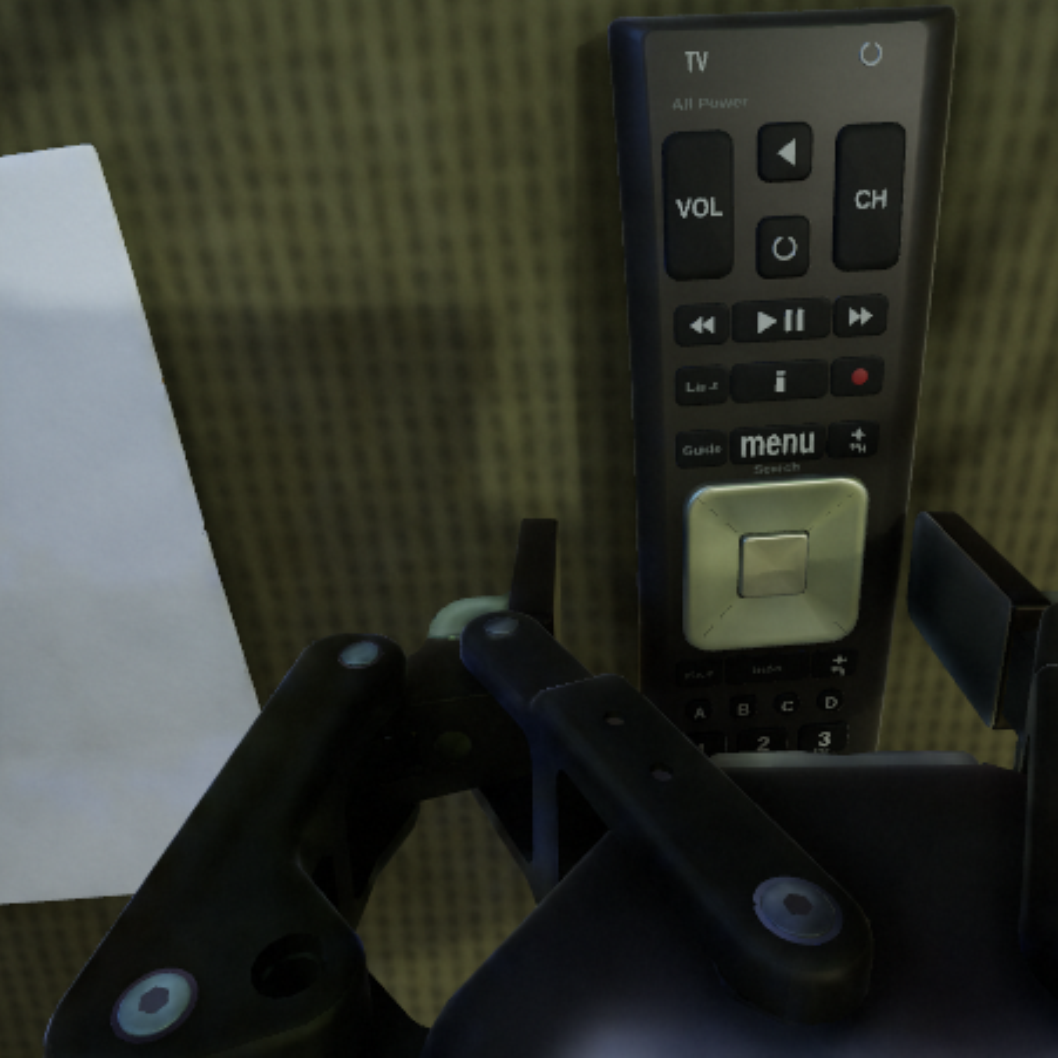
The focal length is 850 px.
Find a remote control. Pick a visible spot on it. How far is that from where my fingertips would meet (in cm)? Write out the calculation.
Where the fingertips would meet: pixel (730, 546), depth ≈ 17.0 cm
Remote control: pixel (787, 209), depth ≈ 13.9 cm
Forward = object depth - fingertip depth = 13.9 - 17.0 = -3.1 cm
Right of the fingertips ≈ 0.4 cm
Down from the fingertips ≈ -5.8 cm
Distance = √(forward² + right² + down²) = √((-3.1)² + 0.4² + (-5.8)²) = 6.6 cm
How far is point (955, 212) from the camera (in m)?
0.156
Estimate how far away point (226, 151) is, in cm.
15.2
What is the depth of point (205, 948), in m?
0.071
